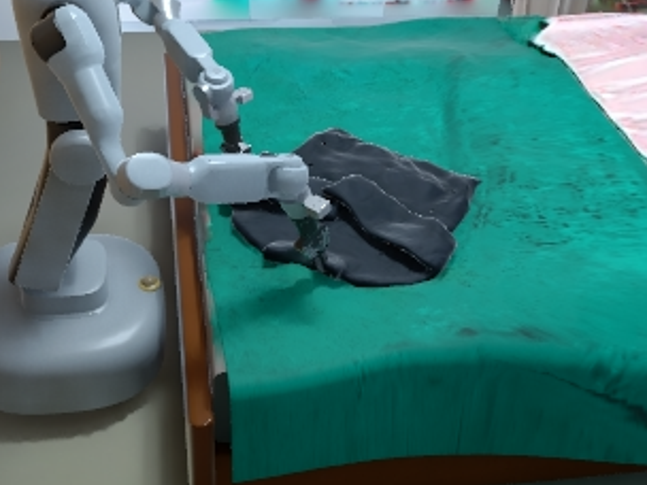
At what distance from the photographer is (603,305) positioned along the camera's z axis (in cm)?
249.3

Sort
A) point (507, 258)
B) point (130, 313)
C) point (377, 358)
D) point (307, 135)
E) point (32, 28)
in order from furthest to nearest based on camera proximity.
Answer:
point (307, 135) → point (130, 313) → point (507, 258) → point (377, 358) → point (32, 28)

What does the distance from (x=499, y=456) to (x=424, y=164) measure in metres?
0.818

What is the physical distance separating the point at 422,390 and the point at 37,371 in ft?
3.315

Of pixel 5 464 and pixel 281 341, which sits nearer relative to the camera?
pixel 281 341

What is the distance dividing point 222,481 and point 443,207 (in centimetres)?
89.8

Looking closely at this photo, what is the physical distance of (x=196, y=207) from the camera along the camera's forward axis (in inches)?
109.31

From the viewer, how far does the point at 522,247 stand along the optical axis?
2.658m

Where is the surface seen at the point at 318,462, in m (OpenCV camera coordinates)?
(-0.012, 0.504, 2.402)

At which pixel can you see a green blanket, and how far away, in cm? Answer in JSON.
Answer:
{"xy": [592, 239], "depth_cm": 271.2}

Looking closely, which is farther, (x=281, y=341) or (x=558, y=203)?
(x=558, y=203)

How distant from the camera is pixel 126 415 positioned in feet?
9.391

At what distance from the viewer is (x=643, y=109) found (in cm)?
321.5

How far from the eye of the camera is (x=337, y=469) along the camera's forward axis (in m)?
2.516

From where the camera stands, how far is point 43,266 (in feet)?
8.820

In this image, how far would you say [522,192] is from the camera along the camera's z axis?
2.850 meters

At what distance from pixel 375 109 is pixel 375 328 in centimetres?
98.1

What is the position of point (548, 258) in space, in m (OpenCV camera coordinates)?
(0.567, 0.040, 2.627)
